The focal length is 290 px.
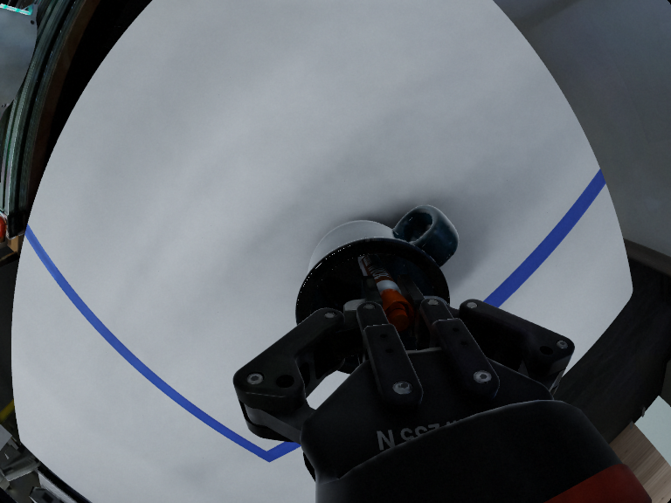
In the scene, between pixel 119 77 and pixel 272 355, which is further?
pixel 119 77

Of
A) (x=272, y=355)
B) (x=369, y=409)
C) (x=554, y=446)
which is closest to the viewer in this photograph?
(x=554, y=446)

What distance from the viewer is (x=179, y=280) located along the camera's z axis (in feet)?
0.885

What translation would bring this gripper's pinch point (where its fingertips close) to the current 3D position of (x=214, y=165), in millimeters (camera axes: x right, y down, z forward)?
(-141, -102, 64)

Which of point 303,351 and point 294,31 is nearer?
point 303,351

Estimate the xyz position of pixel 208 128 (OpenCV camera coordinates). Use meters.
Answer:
(-0.116, -0.112, 0.228)

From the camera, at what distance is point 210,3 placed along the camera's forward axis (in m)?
0.188

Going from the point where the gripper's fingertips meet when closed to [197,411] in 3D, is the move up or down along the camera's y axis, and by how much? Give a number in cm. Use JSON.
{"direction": "down", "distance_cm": 20.1}

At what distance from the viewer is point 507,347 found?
0.109m

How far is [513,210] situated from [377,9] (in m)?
0.240

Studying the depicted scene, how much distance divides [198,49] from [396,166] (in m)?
0.221

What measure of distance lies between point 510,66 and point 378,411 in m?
0.321

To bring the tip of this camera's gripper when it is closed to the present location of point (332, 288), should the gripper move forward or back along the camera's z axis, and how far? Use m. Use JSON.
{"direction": "forward", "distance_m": 0.085}

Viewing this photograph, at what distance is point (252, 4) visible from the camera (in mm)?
193

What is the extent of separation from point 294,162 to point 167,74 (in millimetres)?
163

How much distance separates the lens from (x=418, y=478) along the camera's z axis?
3.4cm

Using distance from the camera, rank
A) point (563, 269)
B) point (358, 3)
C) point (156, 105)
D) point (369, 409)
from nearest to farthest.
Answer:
point (369, 409), point (358, 3), point (156, 105), point (563, 269)

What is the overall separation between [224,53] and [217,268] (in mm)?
208

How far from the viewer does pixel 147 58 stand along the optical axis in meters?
0.201

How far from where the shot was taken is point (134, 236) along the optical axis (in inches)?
10.01

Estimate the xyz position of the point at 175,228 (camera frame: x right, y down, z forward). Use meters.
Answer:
(-0.159, -0.023, 0.254)

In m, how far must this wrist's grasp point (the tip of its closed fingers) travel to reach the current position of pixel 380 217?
0.099

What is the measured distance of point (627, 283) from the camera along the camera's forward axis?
29.3cm

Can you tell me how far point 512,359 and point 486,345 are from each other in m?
0.016

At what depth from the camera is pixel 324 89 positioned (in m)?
0.222

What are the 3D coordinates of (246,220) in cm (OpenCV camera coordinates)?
(-8.1, -2.8, 25.4)
